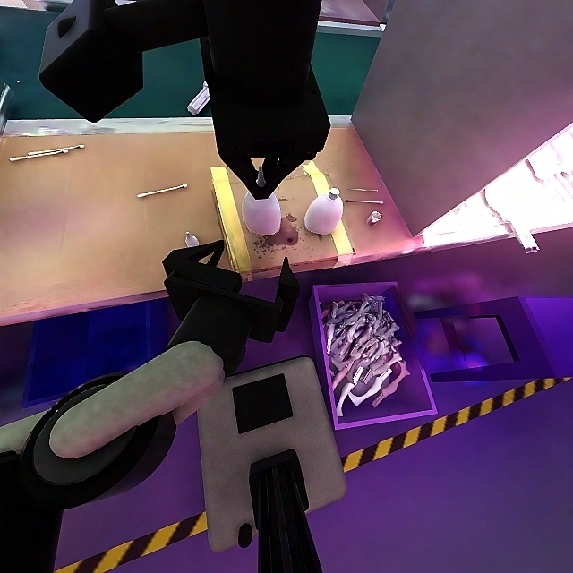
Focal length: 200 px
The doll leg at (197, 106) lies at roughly 0.374 metres from the camera.
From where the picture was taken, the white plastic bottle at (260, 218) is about 0.233 metres away.
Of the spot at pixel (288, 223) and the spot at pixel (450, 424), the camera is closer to the spot at pixel (288, 223).
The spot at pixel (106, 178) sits 0.301 metres from the camera.
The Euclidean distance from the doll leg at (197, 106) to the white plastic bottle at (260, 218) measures 0.327 metres.
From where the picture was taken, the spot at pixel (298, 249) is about 0.288 metres away.
